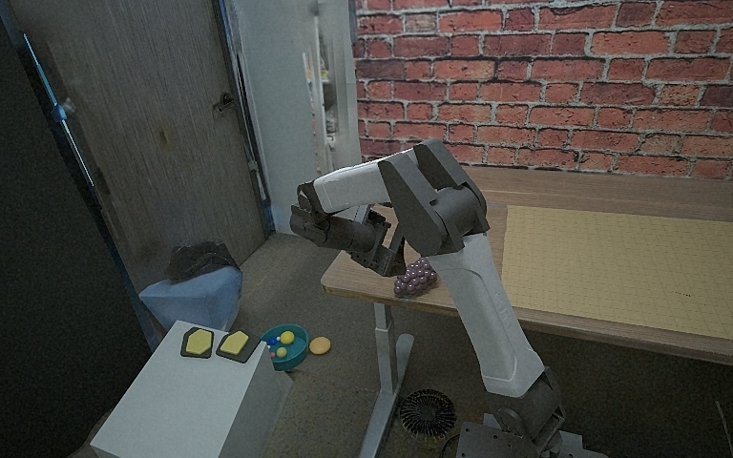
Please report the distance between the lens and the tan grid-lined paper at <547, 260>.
approximately 1.00 m
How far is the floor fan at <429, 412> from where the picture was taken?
approximately 1.55 m
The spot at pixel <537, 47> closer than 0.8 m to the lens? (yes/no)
no
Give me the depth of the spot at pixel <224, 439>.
approximately 1.31 m
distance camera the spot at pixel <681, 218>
approximately 1.10 m
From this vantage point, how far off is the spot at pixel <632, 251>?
approximately 0.99 m
